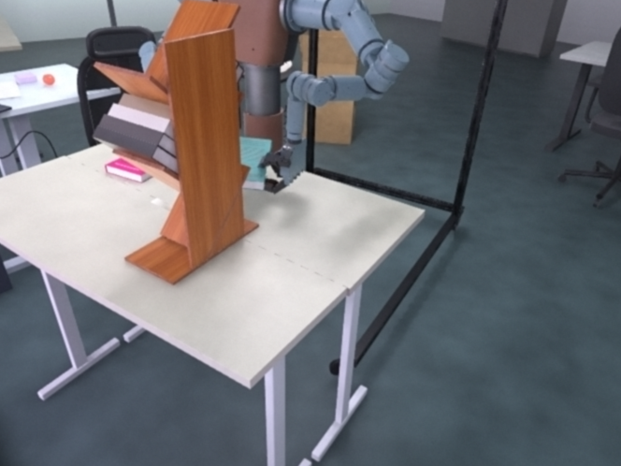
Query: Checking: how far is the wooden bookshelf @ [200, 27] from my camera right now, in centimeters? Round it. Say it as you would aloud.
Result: One hundred one centimetres.
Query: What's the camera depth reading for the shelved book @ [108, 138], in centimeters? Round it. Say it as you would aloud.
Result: Ninety-eight centimetres.
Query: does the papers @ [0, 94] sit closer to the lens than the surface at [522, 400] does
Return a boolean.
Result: False
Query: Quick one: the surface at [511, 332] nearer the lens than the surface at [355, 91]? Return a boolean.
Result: False
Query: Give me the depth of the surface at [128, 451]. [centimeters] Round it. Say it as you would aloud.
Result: One hundred sixty-one centimetres.
